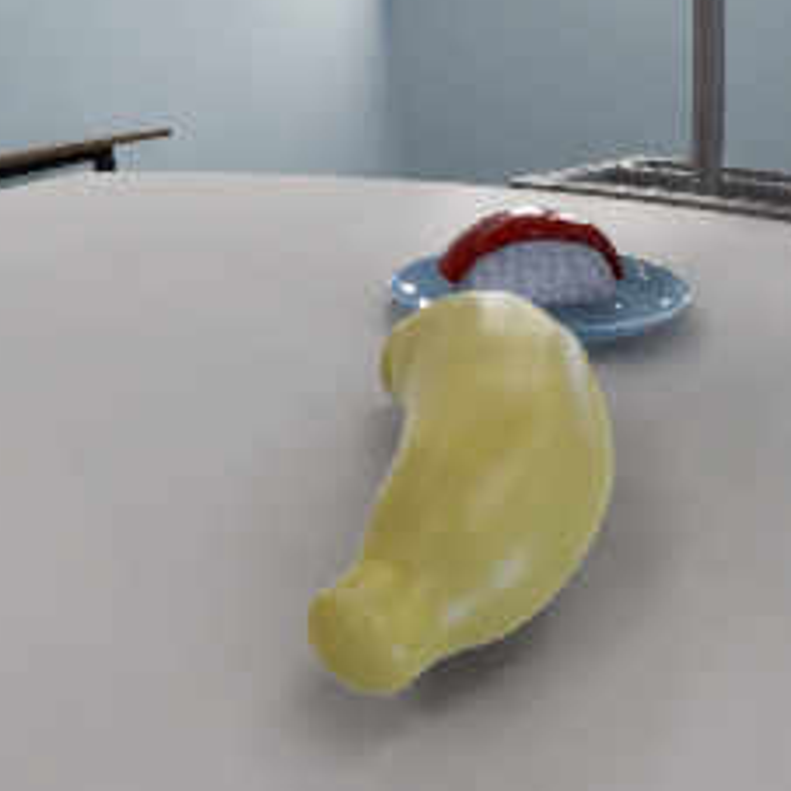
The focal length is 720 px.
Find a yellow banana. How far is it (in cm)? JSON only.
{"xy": [519, 488], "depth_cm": 7.8}
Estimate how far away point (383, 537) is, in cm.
7.8
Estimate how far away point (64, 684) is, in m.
0.08
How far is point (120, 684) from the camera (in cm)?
8.2
